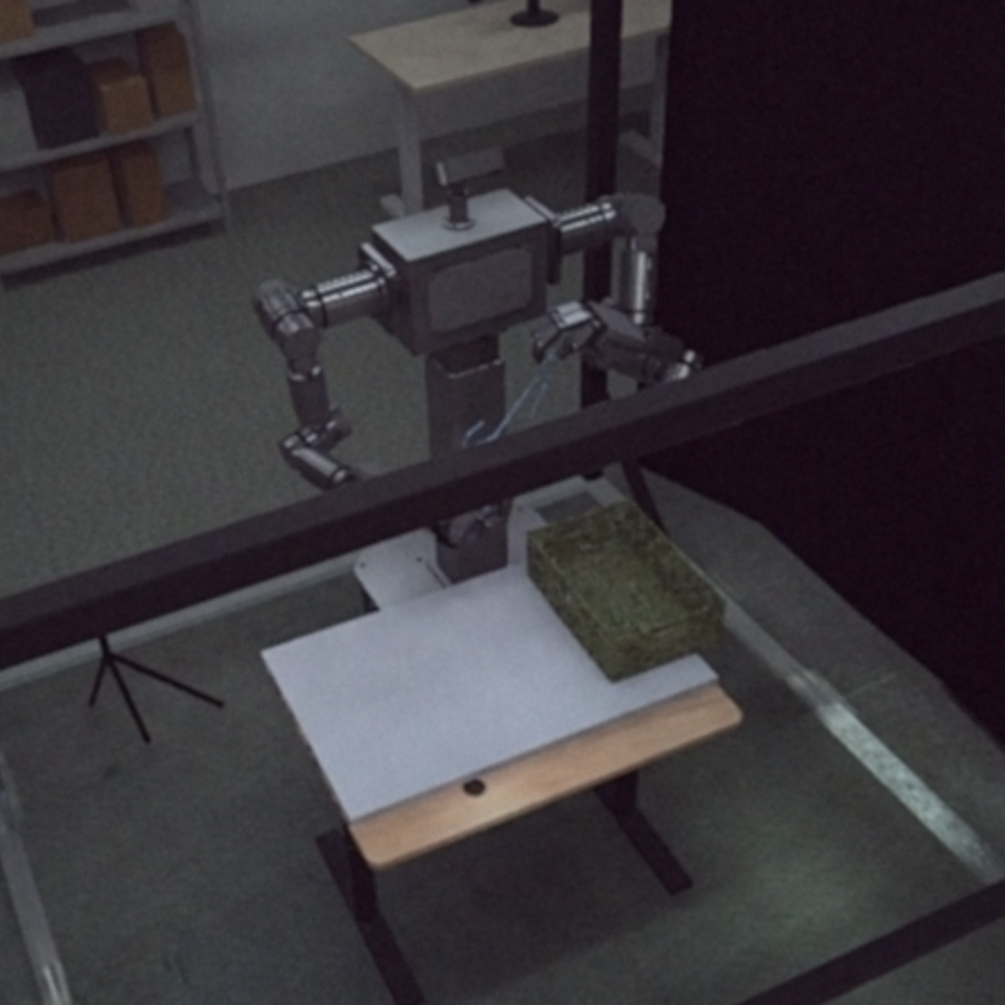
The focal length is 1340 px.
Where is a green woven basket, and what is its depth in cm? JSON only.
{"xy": [640, 658], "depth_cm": 269.1}
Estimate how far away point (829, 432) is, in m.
3.515
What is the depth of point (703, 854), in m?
3.119
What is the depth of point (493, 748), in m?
2.602
